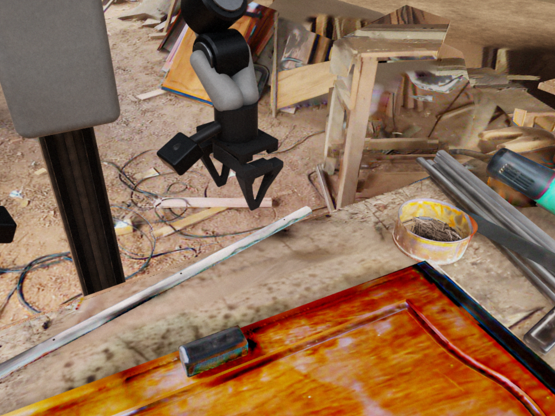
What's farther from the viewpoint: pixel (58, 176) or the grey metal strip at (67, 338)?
pixel (58, 176)

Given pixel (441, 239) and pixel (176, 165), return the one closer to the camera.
pixel (176, 165)

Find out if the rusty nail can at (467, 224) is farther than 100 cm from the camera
nope

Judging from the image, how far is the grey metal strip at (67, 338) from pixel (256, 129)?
approx. 35.1 cm

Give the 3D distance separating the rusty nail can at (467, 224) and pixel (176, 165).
approx. 47.0 cm

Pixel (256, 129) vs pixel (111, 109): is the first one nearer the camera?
yep

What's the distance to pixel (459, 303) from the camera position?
approx. 61.5 cm

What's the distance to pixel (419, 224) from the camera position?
approx. 78.4 cm

